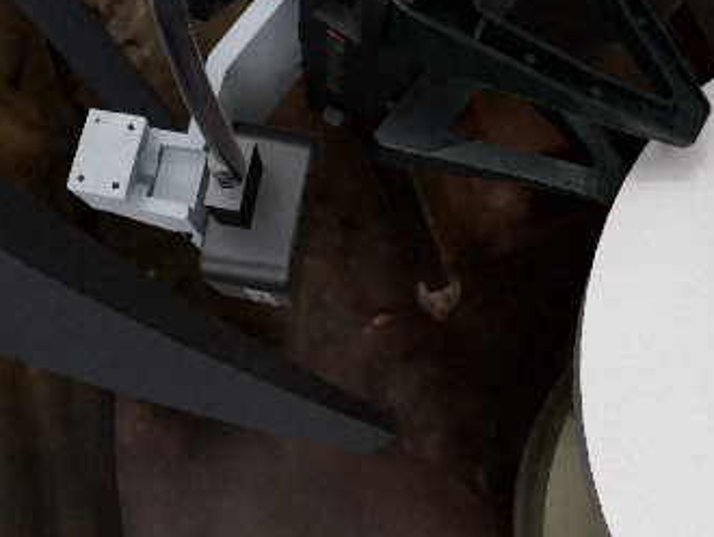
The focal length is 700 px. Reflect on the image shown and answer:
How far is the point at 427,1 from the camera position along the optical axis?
0.485 ft

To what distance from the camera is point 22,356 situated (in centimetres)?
25.3

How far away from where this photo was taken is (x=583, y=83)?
0.158 meters

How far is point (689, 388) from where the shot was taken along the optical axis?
154 millimetres

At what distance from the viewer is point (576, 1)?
0.560 metres

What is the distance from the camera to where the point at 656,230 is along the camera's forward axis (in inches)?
6.64

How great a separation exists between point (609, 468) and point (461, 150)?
10.7 cm

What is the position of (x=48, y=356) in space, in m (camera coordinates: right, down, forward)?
(-0.126, 0.036, 0.264)

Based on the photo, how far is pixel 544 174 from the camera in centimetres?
21.1

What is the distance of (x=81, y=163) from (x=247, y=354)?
0.292 m

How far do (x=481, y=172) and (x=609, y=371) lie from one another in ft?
0.270

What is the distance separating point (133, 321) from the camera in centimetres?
28.2

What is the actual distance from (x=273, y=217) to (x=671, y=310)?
10.1 cm

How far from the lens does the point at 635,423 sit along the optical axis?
155 mm

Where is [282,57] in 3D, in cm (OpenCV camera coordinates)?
(-2.2, -5.9, 19.1)

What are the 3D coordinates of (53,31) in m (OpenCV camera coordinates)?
(-0.287, -0.205, 0.577)
